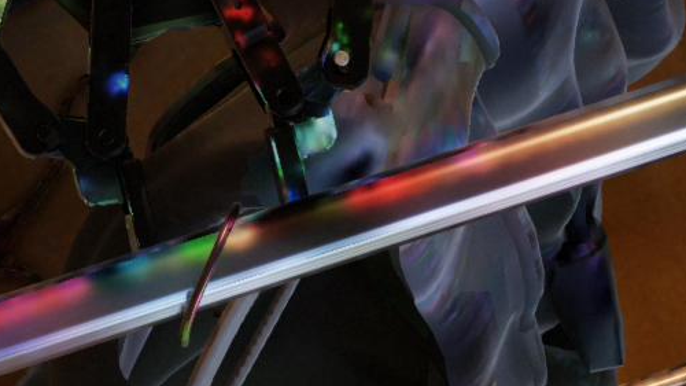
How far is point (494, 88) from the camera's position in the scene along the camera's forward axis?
5.897ft

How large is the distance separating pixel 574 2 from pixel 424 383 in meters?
0.73

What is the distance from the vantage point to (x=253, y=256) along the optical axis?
1.53m

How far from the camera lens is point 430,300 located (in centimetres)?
189.4

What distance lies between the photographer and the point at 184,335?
5.061 ft

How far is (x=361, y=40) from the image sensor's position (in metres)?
1.59

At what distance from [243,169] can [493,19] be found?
0.15 metres

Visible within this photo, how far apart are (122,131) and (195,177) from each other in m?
0.07

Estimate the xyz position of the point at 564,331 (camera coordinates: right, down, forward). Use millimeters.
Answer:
(95, 59, 2267)

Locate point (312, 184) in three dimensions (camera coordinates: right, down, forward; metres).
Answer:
(-0.009, -0.003, 1.628)

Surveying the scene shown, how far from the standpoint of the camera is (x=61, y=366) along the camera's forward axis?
5.473 feet

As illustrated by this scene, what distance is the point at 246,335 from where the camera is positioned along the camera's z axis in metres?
2.46

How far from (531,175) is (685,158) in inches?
66.98

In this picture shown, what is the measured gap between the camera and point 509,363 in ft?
6.96

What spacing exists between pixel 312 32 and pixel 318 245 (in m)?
0.17

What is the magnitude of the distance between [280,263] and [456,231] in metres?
0.30

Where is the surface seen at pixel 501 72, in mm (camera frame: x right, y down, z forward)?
(53, -41, 1788)

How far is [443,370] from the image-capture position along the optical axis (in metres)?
2.30
